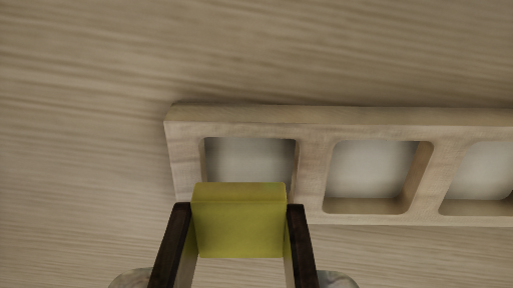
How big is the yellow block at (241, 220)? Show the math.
Physical size ~ 3.1 cm
Endpoints: (193, 220), (285, 220)
Size in the image = 285 - 193 = 92 px
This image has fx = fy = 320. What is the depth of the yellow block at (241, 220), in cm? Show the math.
Depth = focal length * physical size / size in the image = 320 * 3.1 / 92 = 10.8 cm
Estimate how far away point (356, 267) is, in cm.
18.8
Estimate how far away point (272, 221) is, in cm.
10.9
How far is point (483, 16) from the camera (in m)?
0.108
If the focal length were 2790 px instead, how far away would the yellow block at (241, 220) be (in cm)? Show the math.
Depth = focal length * physical size / size in the image = 2790 * 3.1 / 92 = 94.0 cm
